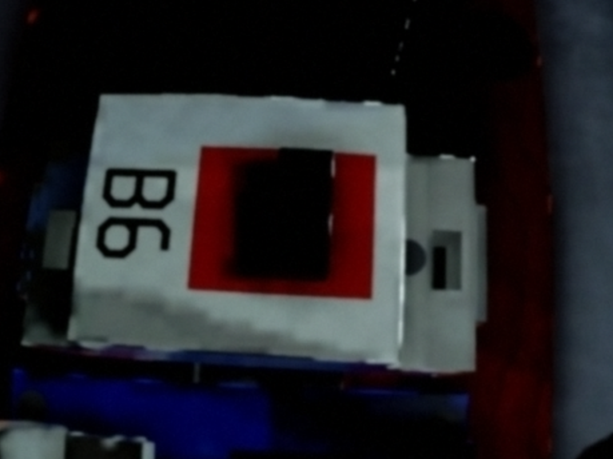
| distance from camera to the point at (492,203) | 5.2 inches |
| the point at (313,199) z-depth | 3.1 inches |
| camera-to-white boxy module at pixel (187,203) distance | 3.4 inches |
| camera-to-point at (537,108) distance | 5.4 inches |
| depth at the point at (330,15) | 2.9 inches |
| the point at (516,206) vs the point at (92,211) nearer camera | the point at (92,211) |
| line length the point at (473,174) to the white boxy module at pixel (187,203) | 1.9 inches |
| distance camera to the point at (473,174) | 4.2 inches |
